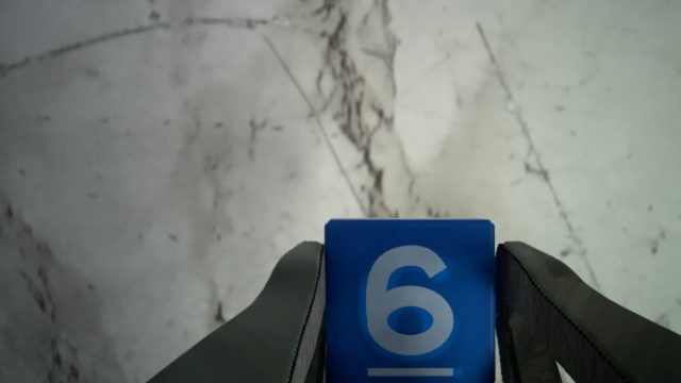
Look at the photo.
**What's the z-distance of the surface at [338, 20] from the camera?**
roughly 186 mm

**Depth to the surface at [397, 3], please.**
roughly 185 mm

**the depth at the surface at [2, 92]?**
roughly 188 mm

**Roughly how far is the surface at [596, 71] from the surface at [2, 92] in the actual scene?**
roughly 153 mm

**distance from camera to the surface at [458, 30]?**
roughly 186 mm

